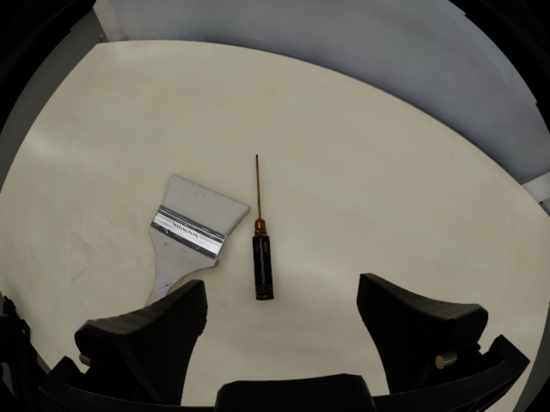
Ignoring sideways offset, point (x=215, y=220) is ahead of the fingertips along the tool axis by 123 millimetres.
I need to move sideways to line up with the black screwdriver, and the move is 18 millimetres to the left.
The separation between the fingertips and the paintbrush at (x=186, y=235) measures 151 millimetres.
